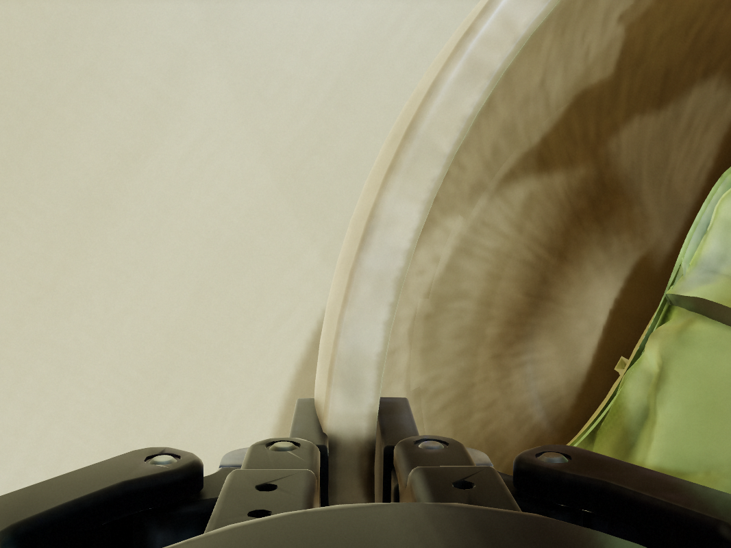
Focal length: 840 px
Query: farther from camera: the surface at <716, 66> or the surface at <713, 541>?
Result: the surface at <716, 66>
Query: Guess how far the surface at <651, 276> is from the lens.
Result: about 29.0 cm
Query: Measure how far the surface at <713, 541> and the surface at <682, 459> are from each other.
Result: about 13.1 cm
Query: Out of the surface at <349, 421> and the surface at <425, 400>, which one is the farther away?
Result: the surface at <425, 400>
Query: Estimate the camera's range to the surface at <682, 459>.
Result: about 22.9 cm
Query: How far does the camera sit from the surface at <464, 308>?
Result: about 25.9 cm
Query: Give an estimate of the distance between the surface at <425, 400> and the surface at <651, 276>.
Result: about 9.8 cm
